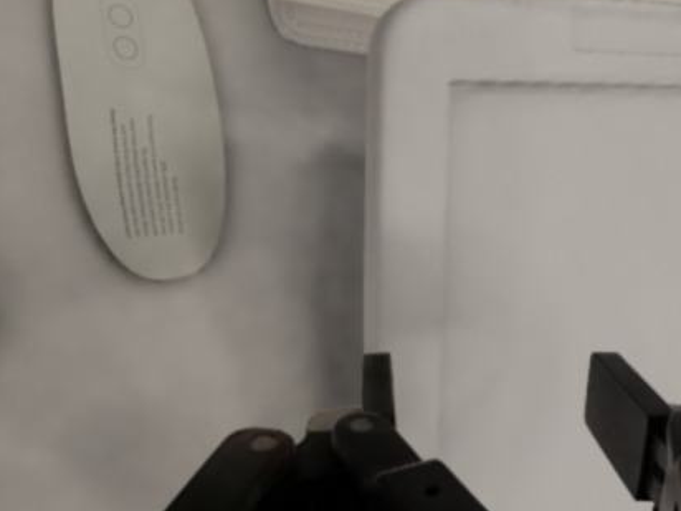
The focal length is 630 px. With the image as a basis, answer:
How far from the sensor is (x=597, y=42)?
21.1 centimetres

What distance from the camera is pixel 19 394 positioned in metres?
0.250

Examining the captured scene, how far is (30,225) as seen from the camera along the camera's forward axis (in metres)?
0.260

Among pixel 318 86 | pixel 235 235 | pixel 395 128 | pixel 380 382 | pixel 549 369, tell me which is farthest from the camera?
pixel 318 86

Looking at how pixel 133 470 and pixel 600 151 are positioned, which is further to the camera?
pixel 133 470

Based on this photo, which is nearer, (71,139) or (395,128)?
(395,128)

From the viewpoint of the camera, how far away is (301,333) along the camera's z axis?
0.289m

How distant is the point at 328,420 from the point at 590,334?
0.502 feet

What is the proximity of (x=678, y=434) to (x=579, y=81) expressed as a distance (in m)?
0.135

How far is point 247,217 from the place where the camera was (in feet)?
0.944

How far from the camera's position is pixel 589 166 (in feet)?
0.742

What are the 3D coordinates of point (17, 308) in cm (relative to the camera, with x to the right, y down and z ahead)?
(-12.5, 2.1, 25.4)

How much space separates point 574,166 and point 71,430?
0.719 feet

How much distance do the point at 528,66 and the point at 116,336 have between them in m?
0.189

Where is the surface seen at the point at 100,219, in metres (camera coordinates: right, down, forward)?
(-0.095, -0.014, 0.261)

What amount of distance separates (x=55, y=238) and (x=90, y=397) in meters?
0.065

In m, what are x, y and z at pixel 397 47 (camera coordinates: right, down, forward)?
(0.017, -0.060, 0.186)

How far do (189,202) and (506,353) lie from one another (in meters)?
0.148

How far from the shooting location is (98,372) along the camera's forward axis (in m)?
0.260

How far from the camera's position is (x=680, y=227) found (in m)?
0.249

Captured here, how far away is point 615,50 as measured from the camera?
0.214 meters

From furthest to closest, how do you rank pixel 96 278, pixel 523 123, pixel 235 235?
pixel 235 235 → pixel 96 278 → pixel 523 123

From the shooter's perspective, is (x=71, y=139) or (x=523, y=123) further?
(x=71, y=139)
